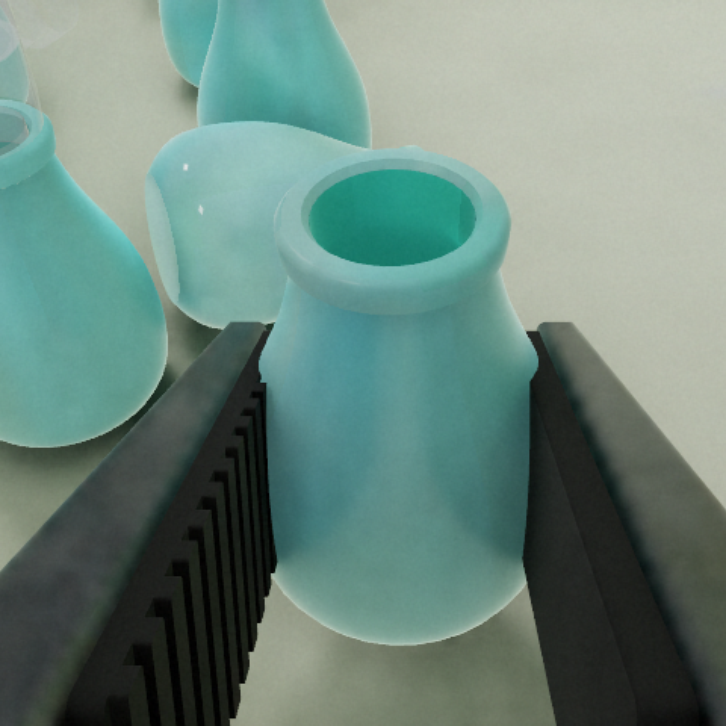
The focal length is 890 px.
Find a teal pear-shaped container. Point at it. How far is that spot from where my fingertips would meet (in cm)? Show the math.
Where the fingertips would meet: at (401, 413), depth ≈ 10.5 cm
Teal pear-shaped container: at (412, 534), depth ≈ 8.3 cm
Forward = object depth - fingertip depth = 8.3 - 10.5 = -2.2 cm
Right of the fingertips ≈ 0.1 cm
Down from the fingertips ≈ 1.0 cm
Straight-line distance = sqrt(forward^2 + right^2 + down^2) = sqrt((-2.2)^2 + 0.1^2 + 1.0^2) = 2.4 cm
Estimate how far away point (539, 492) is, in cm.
8.0
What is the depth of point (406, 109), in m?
0.229
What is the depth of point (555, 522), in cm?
7.0
